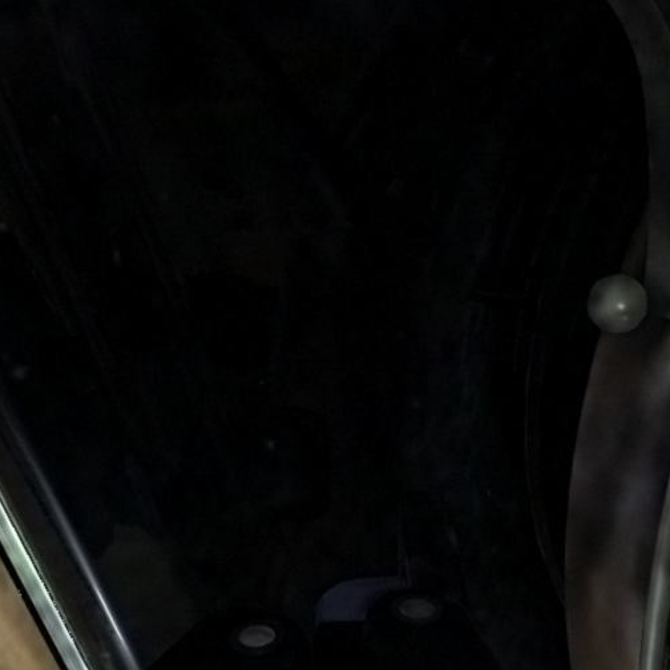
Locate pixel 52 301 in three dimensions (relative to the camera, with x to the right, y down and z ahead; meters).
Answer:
(-0.037, -0.004, 0.135)

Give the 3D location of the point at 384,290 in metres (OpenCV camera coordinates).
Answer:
(0.008, -0.007, 0.170)

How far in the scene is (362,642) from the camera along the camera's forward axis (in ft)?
0.398

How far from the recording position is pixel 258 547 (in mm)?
169

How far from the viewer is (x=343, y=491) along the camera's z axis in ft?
0.576

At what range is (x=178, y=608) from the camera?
155 mm

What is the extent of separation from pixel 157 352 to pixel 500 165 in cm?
6.7

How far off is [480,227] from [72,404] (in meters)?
0.076

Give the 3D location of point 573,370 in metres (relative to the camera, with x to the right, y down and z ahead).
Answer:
(0.042, 0.006, 0.181)

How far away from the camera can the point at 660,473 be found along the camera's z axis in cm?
13.5

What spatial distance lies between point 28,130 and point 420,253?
0.224 ft

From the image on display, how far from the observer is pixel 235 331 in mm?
159

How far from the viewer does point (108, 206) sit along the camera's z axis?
143mm

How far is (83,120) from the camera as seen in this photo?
13.9 cm

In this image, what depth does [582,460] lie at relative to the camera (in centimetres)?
16.2

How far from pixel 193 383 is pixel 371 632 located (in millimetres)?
56
